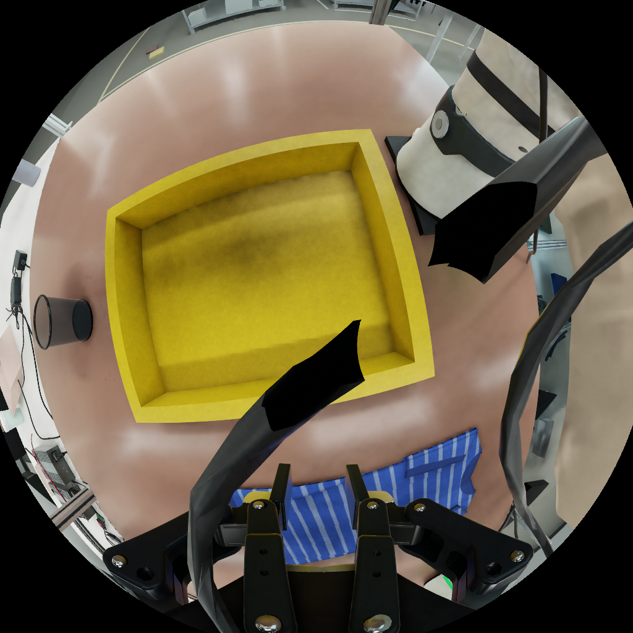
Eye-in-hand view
The vector from pixel [301, 220] to the black pen holder seen at [74, 321] has a length of 40.6 cm.
The vector from pixel [229, 335] to pixel [149, 474] has a length of 35.2 cm.
The vector from pixel [354, 411] to pixel [389, 109] has a length of 49.8 cm.
The vector from pixel [459, 336] to pixel [364, 424] has a length of 18.4 cm.
